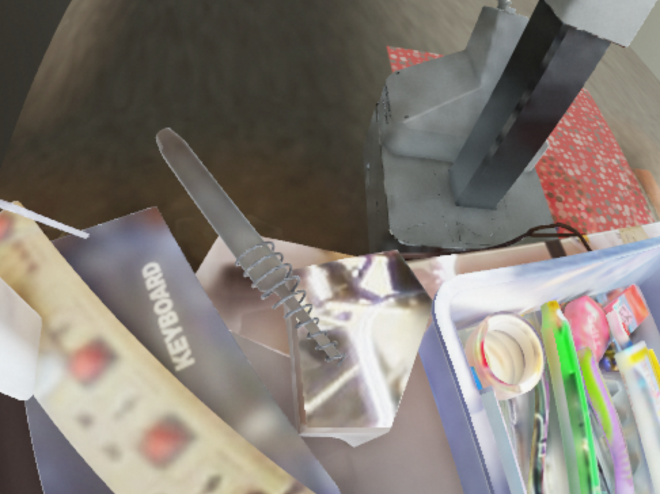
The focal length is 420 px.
<question>Is the spot at pixel (155,354) at less than 100mm from the camera?</question>
<answer>no</answer>
<question>Estimate the distance between the camera and the power strip at (155,445).</question>
<answer>160mm</answer>
<question>From the power strip at (155,445), how far is the grey tapered rod at (236,235)?</question>
<answer>110mm</answer>
<question>From this vantage point, how far off is the spot at pixel (648,392)?</question>
<answer>228mm</answer>
<question>Can you tell me which is farther away, the spot at pixel (177,468) or the grey tapered rod at (236,235)?</question>
<answer>the grey tapered rod at (236,235)</answer>
<question>What's the depth of the spot at pixel (501,390) in this frame?</question>
<answer>230mm</answer>
<question>If I'm looking through this camera, how far away is the spot at pixel (78,418)?</question>
<answer>158mm</answer>
<question>Give an estimate of the distance between the spot at pixel (8,420) and the spot at pixel (365,352).</question>
<answer>218mm</answer>
